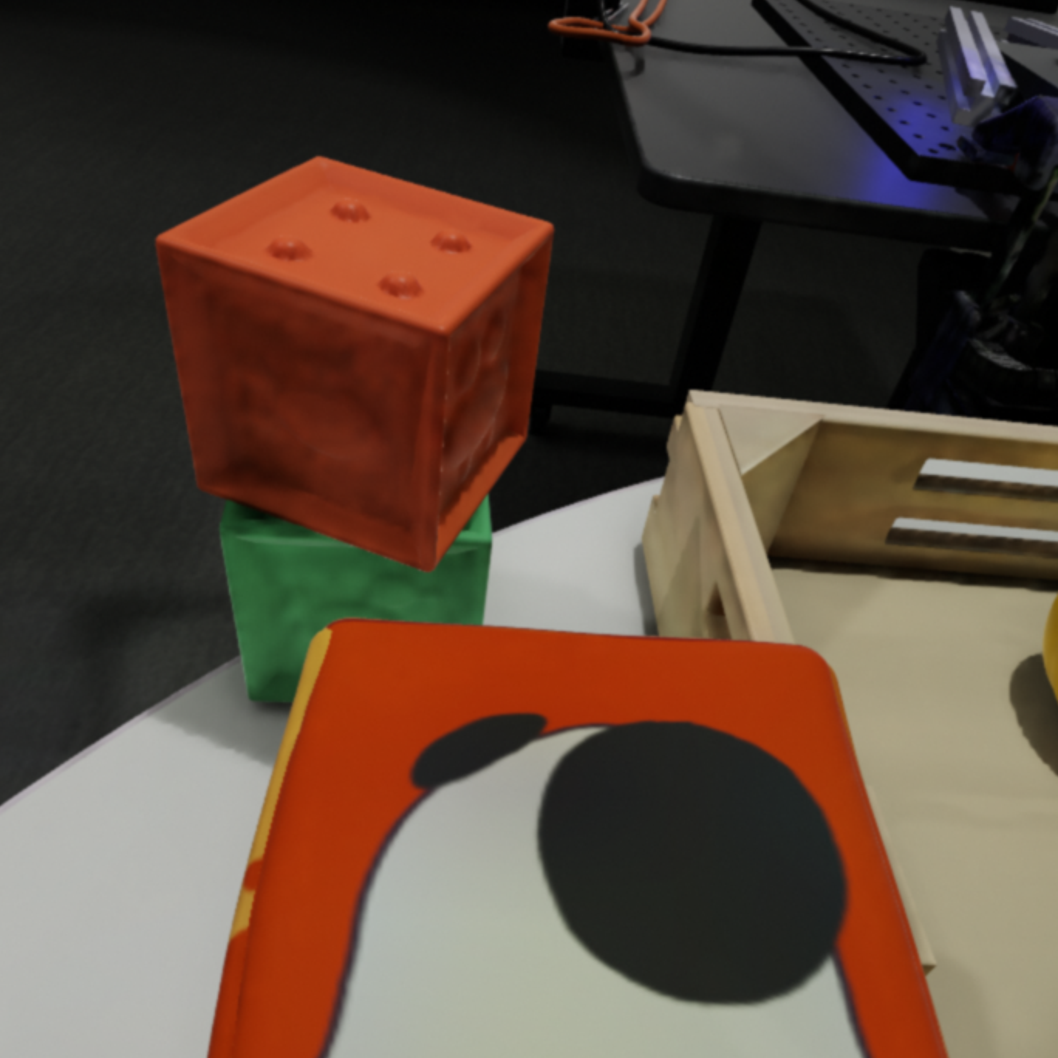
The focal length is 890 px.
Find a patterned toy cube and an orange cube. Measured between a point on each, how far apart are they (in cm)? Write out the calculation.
Patterned toy cube: pixel (506, 883), depth ≈ 9.7 cm
Orange cube: pixel (385, 316), depth ≈ 14.1 cm
Gap in the image plane ≈ 7.7 cm
Depth gap = 14.1 − 9.7 = 4.4 cm
Straight-line distance = √(gap in the image plane² + depth gap²) = √(7.7² + 4.4²) = 8.9 cm
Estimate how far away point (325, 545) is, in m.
0.184
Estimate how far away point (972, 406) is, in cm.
47.1
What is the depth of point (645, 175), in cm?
44.4
